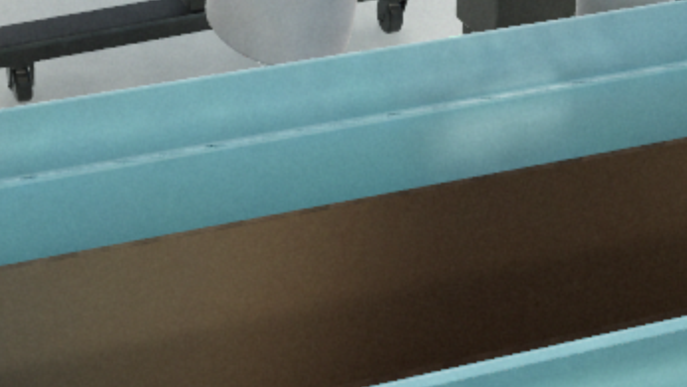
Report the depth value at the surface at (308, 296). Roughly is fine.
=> 0.28m.
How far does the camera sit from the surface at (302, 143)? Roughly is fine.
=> 0.27m.
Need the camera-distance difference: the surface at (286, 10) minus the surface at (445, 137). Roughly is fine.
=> 0.08m.
